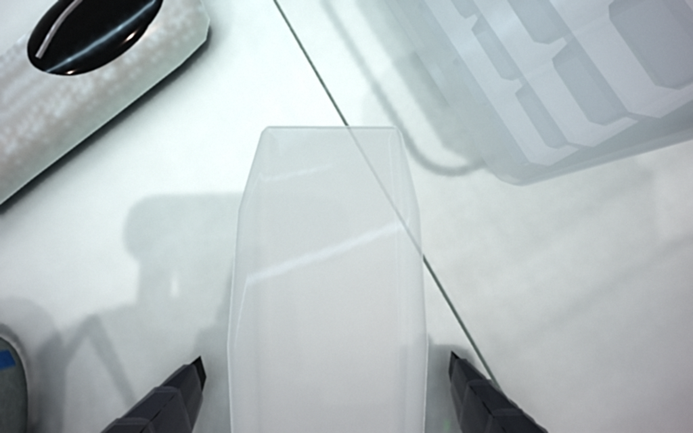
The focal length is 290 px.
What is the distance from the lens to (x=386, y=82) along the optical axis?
130 millimetres

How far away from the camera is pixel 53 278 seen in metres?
0.115

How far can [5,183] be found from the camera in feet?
0.351

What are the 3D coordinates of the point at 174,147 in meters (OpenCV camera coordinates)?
(-0.073, -0.030, 0.124)

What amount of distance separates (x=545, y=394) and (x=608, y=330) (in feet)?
0.120

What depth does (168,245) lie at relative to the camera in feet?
0.387

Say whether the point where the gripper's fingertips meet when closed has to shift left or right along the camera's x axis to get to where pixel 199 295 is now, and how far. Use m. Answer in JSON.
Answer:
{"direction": "left", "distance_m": 0.052}

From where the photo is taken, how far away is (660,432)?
0.367ft

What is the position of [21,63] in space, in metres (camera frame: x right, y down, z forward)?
(-0.113, -0.053, 0.101)

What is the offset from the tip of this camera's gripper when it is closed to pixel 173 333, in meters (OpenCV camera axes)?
(-0.061, -0.007, 0.013)

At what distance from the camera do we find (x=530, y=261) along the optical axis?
12.0cm

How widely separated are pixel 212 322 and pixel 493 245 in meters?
0.118

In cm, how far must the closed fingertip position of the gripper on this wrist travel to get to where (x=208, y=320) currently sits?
5.1

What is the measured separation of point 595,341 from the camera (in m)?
0.116

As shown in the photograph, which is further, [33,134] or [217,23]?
[217,23]

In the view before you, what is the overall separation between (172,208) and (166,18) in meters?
0.072

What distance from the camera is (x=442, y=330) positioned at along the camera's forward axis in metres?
0.115

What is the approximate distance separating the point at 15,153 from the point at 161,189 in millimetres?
46

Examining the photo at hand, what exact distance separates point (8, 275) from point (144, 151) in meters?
0.071

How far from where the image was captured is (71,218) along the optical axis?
11.9cm

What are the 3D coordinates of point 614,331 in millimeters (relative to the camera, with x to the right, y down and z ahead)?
(108, 46, 117)

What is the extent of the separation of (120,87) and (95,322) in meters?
0.091
